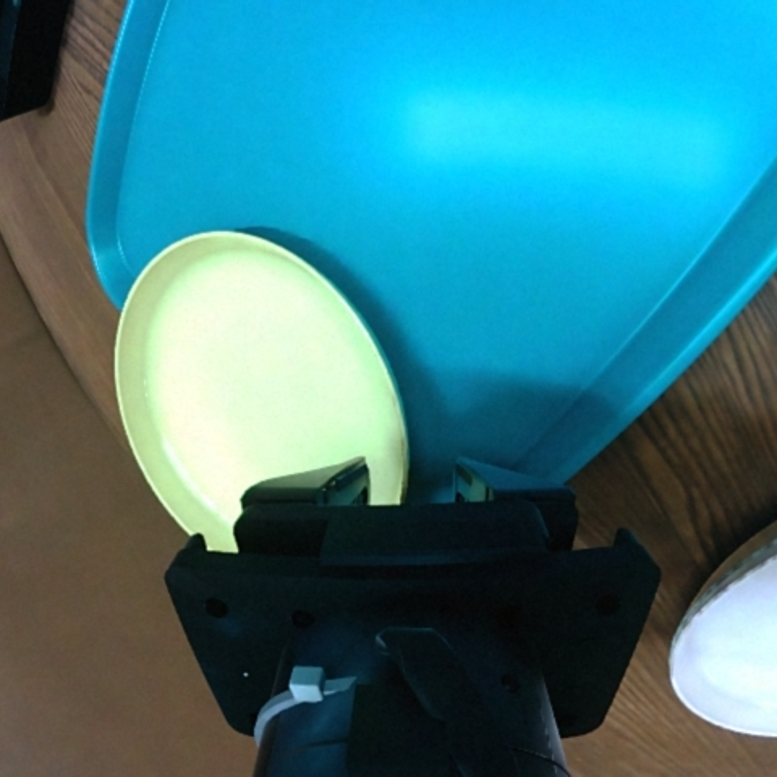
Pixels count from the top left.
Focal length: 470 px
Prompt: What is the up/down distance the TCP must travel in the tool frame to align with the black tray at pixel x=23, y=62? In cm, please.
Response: 24.6cm up.

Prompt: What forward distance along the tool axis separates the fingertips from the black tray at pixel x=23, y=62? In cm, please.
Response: The black tray at pixel x=23, y=62 is 8.0cm ahead.

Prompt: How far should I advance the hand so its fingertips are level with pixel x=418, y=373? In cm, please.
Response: Roughly 2.2cm.

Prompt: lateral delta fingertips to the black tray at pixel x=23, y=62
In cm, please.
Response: Close to 27.0cm to the left.

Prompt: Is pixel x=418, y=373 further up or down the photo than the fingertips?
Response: In the photo, pixel x=418, y=373 appears further up.

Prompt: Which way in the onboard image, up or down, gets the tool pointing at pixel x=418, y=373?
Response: Camera frame says up.

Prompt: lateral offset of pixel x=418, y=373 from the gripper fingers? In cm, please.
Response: Around 0.2cm to the right.

